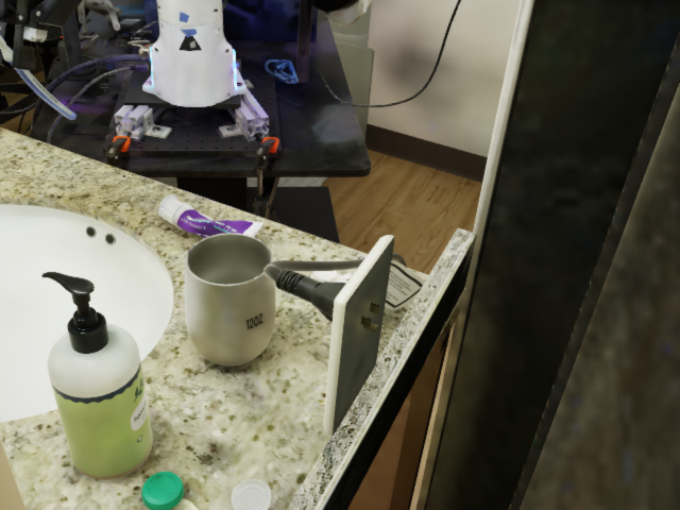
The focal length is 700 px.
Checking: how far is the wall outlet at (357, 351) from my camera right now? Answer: Roughly 42.7 centimeters from the viewpoint.
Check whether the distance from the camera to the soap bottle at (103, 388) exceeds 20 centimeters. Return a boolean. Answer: True
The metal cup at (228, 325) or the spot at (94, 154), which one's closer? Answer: Looks like the metal cup at (228, 325).
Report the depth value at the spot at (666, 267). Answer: Close to 50.7 centimeters.
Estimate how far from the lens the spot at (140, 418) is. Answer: About 55.5 centimeters from the camera.
